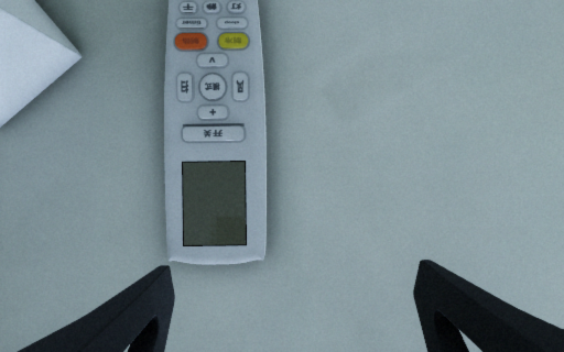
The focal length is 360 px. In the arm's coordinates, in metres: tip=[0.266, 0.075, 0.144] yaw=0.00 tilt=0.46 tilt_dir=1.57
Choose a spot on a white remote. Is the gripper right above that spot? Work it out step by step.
White remote: at (197, 217)
Spot straight below the gripper: (288, 236)
Error right in the picture ~ -0.043 m
Error up in the picture ~ 0.013 m
Picture right, in the arm's axes = (cos(yaw), sin(yaw)) = (cos(0.00), sin(0.00)) = (1.000, 0.000)
Picture up, in the arm's axes = (-sin(yaw), cos(yaw)) = (0.000, 1.000)
Move = error right * picture right + error up * picture up = -0.043 * (1.000, 0.000) + 0.013 * (0.000, 1.000) = (-0.043, 0.013) m
Target = tip + move = (0.266, 0.075) + (-0.043, 0.013) = (0.223, 0.088) m
Length of the move = sqrt((-0.043)**2 + 0.013**2) = 0.045 m
Lined up (within 0.02 m)? 0.045 >= 0.02, so no
